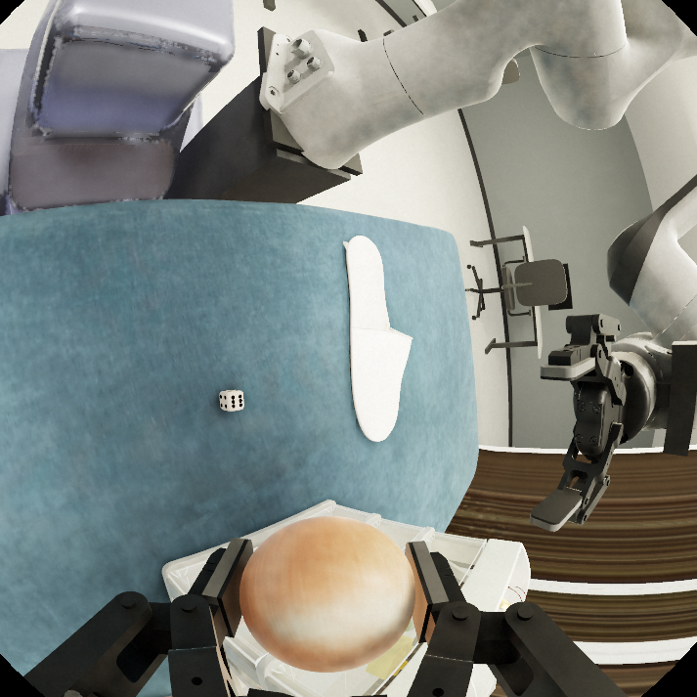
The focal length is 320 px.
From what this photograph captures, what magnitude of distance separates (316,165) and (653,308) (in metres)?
0.417

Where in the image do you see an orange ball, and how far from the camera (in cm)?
[364, 581], 7.5 cm

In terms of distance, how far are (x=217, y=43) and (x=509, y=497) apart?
1.273m

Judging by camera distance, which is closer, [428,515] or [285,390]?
[285,390]

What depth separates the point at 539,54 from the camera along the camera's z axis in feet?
0.572

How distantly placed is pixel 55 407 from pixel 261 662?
0.194 metres

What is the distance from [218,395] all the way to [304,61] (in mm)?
374

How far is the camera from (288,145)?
298 mm

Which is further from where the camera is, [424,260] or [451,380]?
[451,380]

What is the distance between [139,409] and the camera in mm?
191

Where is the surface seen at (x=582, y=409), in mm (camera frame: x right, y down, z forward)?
(160, 42, 176)

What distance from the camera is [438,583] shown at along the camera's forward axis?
81 mm

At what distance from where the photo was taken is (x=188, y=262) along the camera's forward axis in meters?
0.225

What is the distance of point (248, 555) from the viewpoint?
0.102m

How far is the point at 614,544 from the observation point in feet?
2.053

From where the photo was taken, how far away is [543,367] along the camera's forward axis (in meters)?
0.148

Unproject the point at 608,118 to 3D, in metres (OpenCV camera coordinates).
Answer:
(0.280, -0.241, 0.197)

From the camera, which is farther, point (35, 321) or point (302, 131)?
point (302, 131)
